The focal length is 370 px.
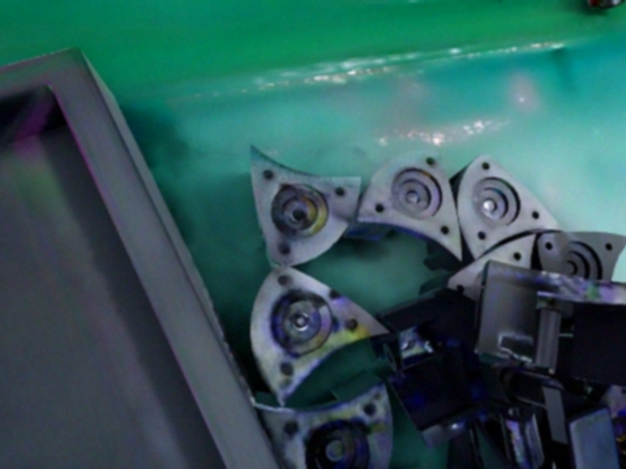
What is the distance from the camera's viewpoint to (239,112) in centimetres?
25.1

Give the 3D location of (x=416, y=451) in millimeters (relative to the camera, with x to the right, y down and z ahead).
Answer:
(62, 128, 214)

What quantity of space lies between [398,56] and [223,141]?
147mm

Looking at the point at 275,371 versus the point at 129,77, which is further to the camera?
the point at 129,77

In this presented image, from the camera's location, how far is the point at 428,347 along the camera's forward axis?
173 millimetres

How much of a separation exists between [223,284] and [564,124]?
28.3 centimetres

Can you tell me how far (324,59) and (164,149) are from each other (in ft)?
0.419

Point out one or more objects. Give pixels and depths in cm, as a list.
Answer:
- grey machine component (385, 205): 20.3 cm

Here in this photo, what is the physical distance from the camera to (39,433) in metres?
0.192

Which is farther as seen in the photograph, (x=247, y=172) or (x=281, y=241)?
(x=247, y=172)

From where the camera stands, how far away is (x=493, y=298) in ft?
0.510

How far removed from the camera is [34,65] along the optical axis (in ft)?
0.640

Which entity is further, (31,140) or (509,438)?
(31,140)

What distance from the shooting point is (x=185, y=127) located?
0.244 metres

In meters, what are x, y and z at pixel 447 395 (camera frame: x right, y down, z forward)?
(0.073, 0.086, 0.193)

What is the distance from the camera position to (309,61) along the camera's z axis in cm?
26.7

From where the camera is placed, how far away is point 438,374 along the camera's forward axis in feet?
0.669

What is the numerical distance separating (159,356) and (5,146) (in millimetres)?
146
